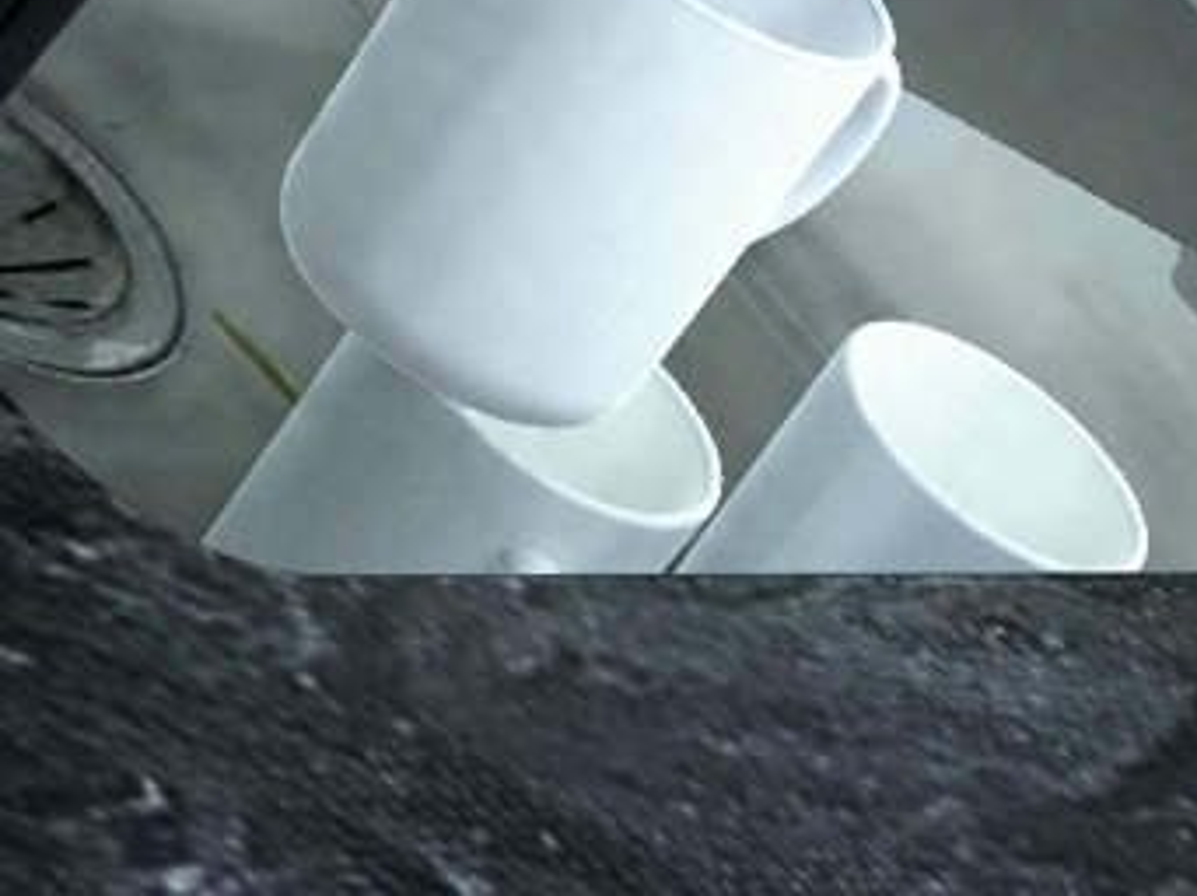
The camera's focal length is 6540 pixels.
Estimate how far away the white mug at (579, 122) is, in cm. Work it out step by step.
Real size ≈ 7.7 cm
Opposite edges: (388, 3), (763, 237)
Size in the image = sqrt((763 - 388)^2 + (237 - 3)^2) = 442 px
Depth = focal length * real size / size in the image = 6540 * 7.7 / 442 = 113.9 cm
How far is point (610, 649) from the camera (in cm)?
107.4
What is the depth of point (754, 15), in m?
1.178
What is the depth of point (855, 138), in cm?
119.8
